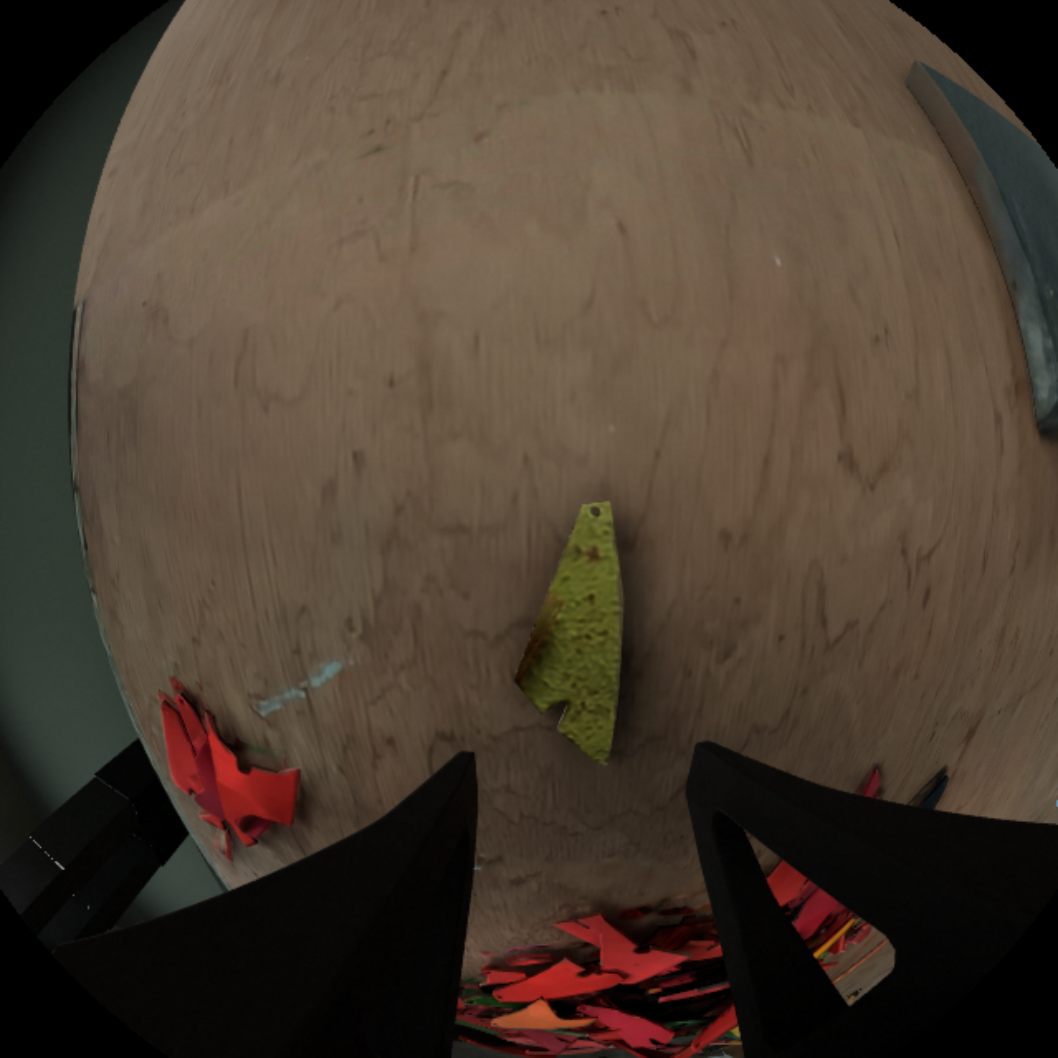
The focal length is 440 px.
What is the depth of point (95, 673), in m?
0.935
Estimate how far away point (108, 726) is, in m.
0.971
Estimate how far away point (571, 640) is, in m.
0.113
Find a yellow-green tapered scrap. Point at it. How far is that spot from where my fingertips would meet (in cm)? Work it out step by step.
Where the fingertips would meet: at (586, 776), depth: about 7.7 cm
Yellow-green tapered scrap: at (586, 638), depth: about 11.3 cm
Forward = object depth - fingertip depth = 11.3 - 7.7 = 3.6 cm
Right of the fingertips: about 0.4 cm
Down from the fingertips: about -2.0 cm
Distance = sqrt(forward^2 + right^2 + down^2) = sqrt(3.6^2 + 0.4^2 + (-2.0)^2) = 4.1 cm
